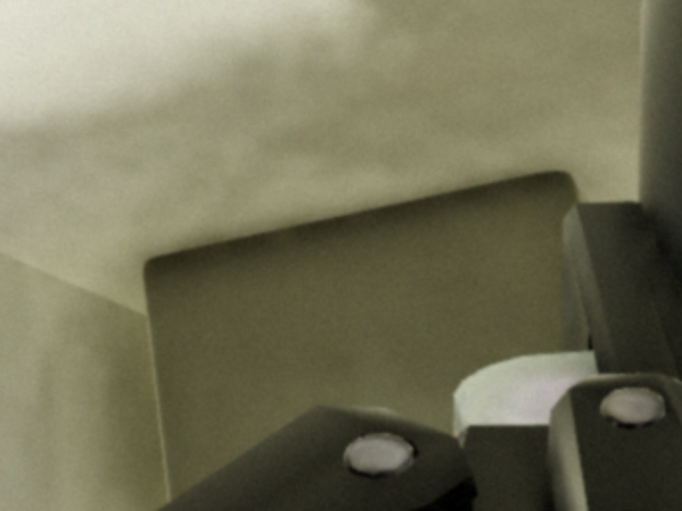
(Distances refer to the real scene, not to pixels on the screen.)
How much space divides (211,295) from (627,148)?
6.6 centimetres

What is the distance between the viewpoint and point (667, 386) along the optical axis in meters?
0.126

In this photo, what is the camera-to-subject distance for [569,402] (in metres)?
0.125

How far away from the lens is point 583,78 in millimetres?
223

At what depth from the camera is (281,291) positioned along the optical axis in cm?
26.9

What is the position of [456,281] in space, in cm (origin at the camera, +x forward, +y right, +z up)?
(26.1, 1.7, -0.4)

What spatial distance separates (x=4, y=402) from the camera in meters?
0.253

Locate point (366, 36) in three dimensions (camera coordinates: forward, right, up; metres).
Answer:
(0.199, 0.003, 0.024)

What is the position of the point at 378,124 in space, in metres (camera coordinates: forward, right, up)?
(0.229, 0.005, 0.017)

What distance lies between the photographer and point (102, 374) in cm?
28.9

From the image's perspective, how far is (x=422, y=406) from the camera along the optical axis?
259 mm

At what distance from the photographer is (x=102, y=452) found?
0.283m

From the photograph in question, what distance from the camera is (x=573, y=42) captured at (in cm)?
21.0
